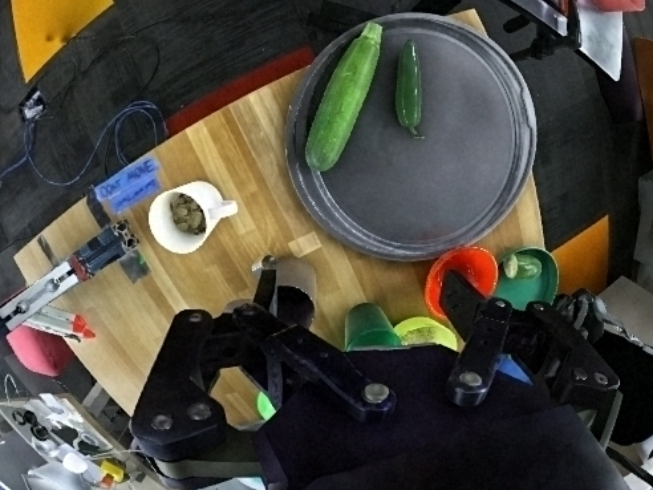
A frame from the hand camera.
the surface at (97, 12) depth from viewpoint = 812 mm
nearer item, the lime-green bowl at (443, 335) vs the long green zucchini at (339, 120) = The long green zucchini
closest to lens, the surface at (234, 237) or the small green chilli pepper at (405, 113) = The small green chilli pepper at (405, 113)
